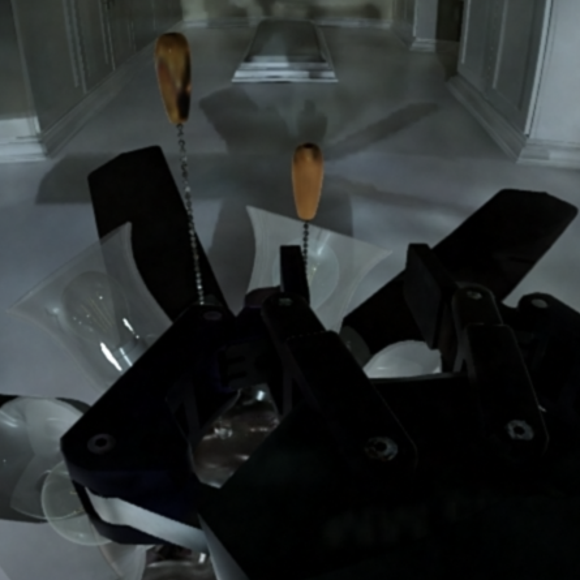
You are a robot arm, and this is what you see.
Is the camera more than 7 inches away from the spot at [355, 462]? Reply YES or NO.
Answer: NO.
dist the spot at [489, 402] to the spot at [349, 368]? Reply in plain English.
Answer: 1 inch
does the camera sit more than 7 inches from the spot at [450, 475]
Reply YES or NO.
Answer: NO.
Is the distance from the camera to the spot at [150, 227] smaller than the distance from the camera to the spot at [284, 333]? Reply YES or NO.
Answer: NO.
